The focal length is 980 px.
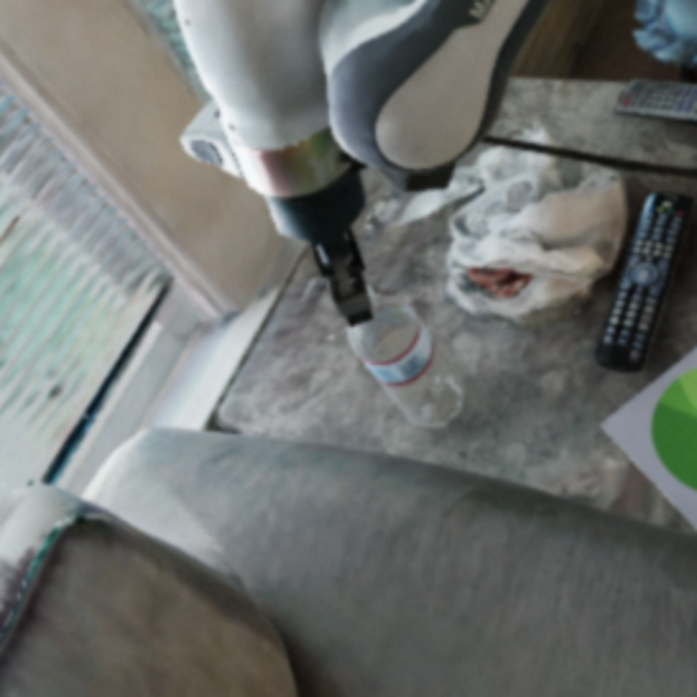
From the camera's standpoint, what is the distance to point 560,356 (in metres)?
0.952

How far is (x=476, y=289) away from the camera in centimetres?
97.9

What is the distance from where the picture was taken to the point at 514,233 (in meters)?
0.976

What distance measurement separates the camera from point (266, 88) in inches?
23.64

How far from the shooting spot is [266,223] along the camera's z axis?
4.012 ft

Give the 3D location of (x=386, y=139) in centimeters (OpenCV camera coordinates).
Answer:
(2.2, -11.8, 53.9)

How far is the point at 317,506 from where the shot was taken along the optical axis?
0.804 meters

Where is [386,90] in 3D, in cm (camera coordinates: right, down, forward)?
(2.1, -14.1, 52.0)

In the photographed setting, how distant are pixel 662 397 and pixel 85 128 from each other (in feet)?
1.996

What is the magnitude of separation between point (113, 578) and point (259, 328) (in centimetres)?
55.8

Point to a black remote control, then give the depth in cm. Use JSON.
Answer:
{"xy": [634, 282], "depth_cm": 92.0}

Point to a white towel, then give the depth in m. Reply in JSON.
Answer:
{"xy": [522, 271], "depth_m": 0.964}

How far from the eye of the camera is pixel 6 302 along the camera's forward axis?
97.5 centimetres

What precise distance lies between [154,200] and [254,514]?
1.311ft

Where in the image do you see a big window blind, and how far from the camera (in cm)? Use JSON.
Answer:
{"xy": [108, 368], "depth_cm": 109.2}

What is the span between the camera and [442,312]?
1038mm
